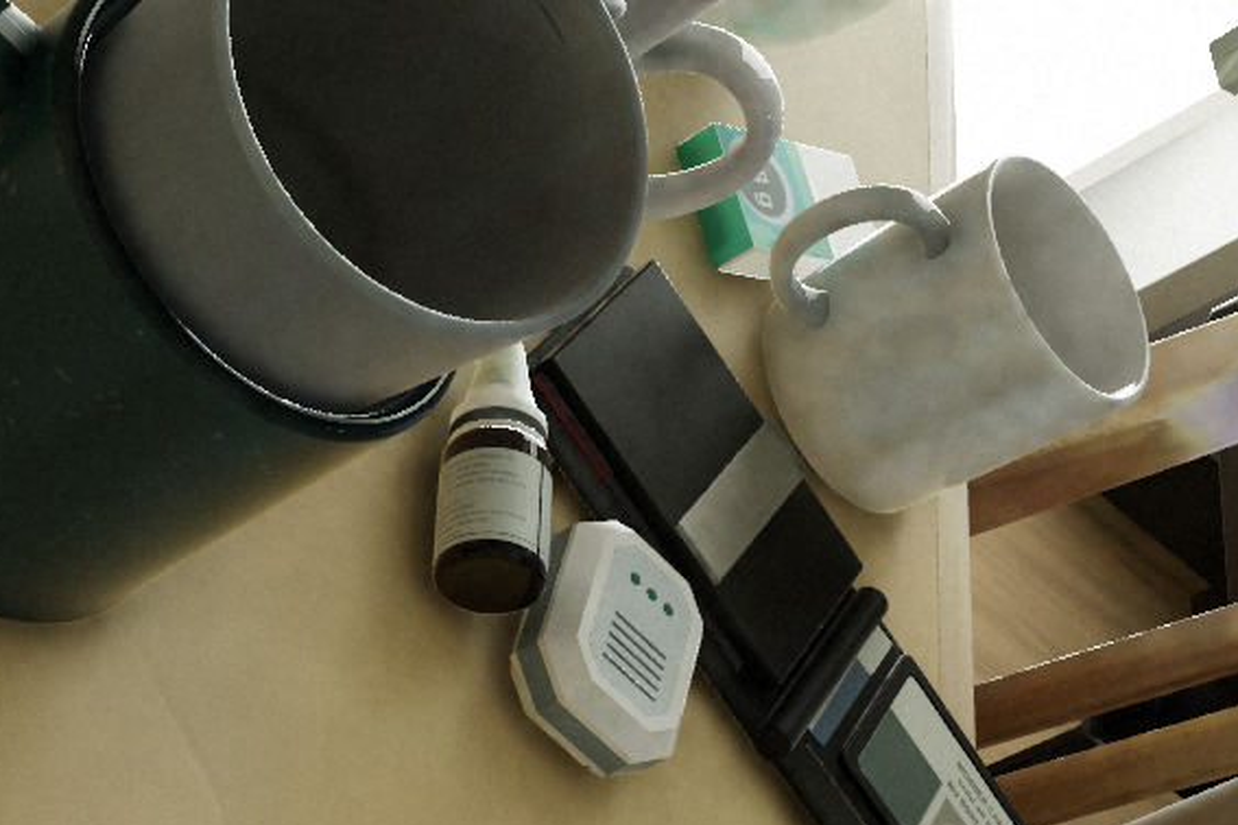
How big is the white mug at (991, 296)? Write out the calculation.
Actual size: about 10.8 cm
Endpoints: (773, 396), (1111, 242)
Size in pixels = sqrt((1111 - 773)^2 + (396 - 242)^2) = 371 px
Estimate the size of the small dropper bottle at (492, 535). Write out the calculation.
Actual size: about 4.4 cm
Endpoints: (487, 615), (499, 425)
Size in pixels = sqrt((499 - 487)^2 + (615 - 425)^2) = 190 px
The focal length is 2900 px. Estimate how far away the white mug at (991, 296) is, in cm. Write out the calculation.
Distance from the camera = focal length * actual size / size in pixels = 2900 * 10.8 / 371 = 84.4 cm
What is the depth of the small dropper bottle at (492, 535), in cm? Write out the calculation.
Distance from the camera = focal length * actual size / size in pixels = 2900 * 4.4 / 190 = 67.2 cm
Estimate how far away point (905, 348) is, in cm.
78.4
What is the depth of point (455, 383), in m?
0.704
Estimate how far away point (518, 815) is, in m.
0.660
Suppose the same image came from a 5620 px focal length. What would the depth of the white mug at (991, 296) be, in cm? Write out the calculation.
Distance from the camera = focal length * actual size / size in pixels = 5620 * 10.8 / 371 = 163.6 cm
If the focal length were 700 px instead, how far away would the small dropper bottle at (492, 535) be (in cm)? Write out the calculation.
Distance from the camera = focal length * actual size / size in pixels = 700 * 4.4 / 190 = 16.2 cm
